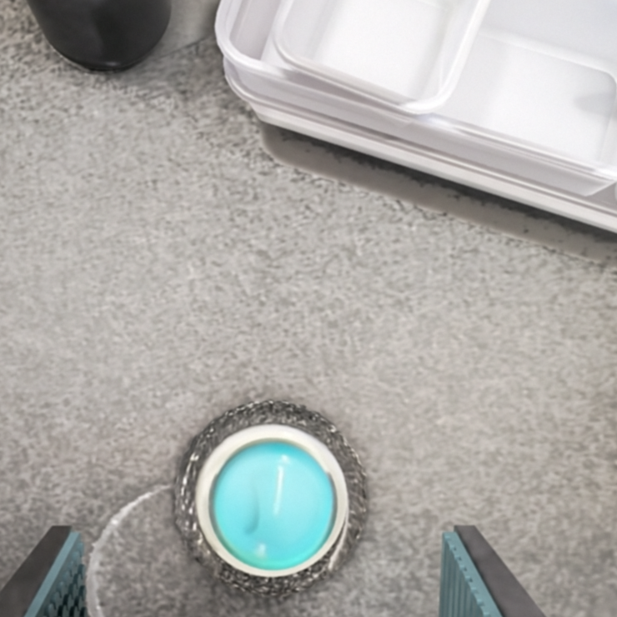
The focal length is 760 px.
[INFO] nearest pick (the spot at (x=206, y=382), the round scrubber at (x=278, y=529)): The round scrubber at (x=278, y=529)
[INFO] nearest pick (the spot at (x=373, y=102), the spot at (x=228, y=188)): The spot at (x=373, y=102)
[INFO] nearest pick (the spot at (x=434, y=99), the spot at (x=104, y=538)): The spot at (x=434, y=99)
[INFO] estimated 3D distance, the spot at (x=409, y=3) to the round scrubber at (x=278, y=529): 24 centimetres
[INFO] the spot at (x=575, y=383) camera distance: 38 centimetres
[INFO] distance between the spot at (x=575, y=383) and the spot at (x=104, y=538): 24 centimetres
